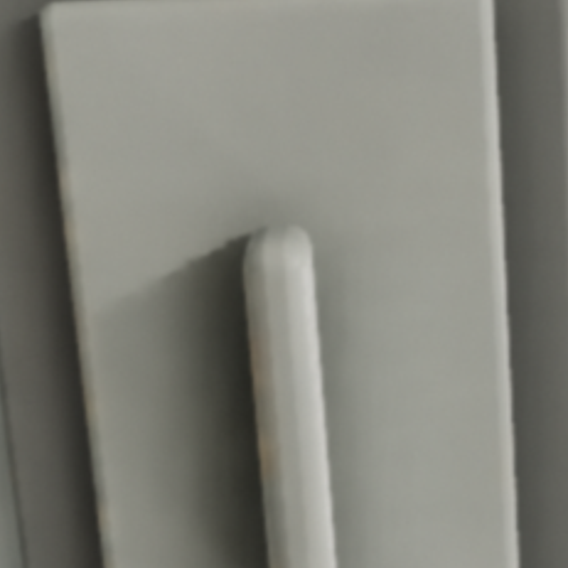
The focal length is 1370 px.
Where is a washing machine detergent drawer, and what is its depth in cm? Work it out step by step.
Position in the image: (229, 485)
Edges: (86, 410), (508, 383)
Size in pixels = sqrt((508 - 86)^2 + (410 - 383)^2) = 423 px
Physical size ≈ 4.9 cm
Depth = focal length * physical size / size in pixels = 1370 * 4.9 / 423 = 15.9 cm
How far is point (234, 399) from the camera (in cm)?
15.7
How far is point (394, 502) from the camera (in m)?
0.160
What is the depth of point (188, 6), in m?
0.147
